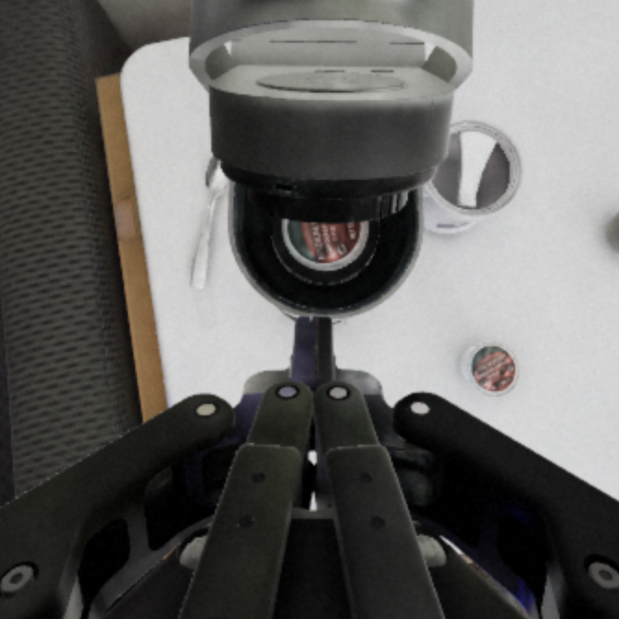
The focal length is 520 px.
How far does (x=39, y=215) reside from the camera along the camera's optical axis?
61.2 centimetres

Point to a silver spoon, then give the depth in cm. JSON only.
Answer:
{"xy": [201, 264], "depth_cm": 55.2}

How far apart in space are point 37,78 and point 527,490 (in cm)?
71.8

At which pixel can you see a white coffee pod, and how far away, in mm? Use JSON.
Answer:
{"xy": [488, 358], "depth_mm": 508}

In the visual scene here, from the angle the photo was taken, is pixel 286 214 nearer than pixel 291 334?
Yes

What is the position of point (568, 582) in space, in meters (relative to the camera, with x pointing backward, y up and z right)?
(-0.088, -0.040, 0.039)

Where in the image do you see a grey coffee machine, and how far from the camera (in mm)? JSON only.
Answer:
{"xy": [291, 13], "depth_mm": 146}

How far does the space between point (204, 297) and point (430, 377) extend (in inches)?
9.79

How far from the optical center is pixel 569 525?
3.73 inches

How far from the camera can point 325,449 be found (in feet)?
0.366

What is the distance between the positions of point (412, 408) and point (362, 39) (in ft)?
0.737

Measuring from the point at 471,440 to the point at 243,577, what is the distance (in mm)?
53

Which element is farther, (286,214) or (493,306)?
(493,306)

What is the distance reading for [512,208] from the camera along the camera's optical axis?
0.557 m

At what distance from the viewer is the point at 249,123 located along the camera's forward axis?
0.563ft

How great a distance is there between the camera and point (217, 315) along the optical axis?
1.826ft

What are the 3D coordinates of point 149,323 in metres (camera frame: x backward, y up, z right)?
(-0.596, -0.009, -0.179)

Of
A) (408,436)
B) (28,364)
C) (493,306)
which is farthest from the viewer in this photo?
(28,364)

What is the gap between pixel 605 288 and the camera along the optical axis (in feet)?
1.818

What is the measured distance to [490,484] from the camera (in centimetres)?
10.8
